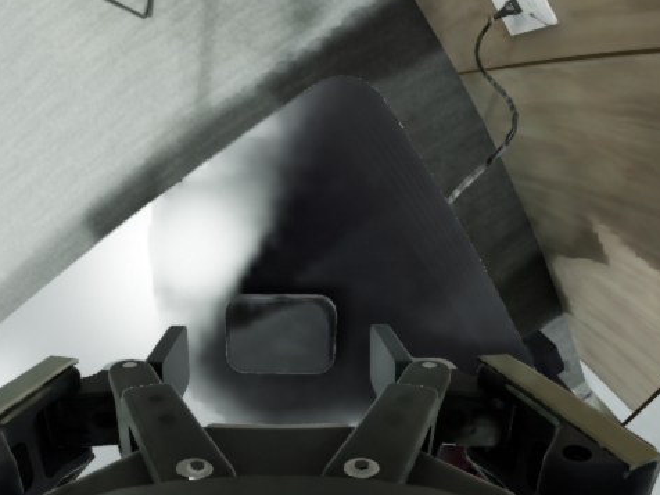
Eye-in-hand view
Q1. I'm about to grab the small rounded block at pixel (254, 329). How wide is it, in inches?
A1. Maybe 1.6in.

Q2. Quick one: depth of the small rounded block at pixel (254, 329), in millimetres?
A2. 176mm from the camera.

